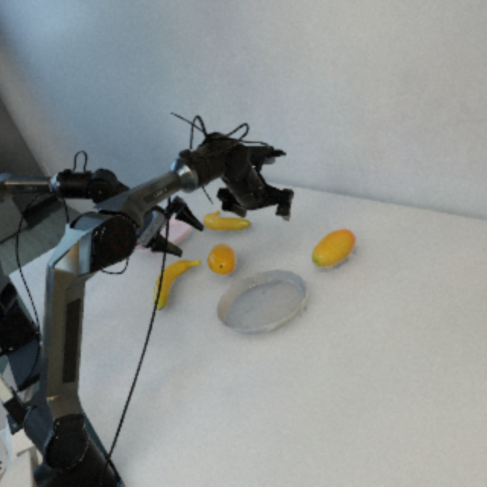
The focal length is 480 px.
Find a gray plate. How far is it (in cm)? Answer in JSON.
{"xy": [265, 314], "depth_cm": 92.6}
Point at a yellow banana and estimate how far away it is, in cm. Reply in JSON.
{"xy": [210, 219], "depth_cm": 131.7}
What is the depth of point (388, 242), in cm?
96.7
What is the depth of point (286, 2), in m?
1.02
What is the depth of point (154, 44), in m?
1.61
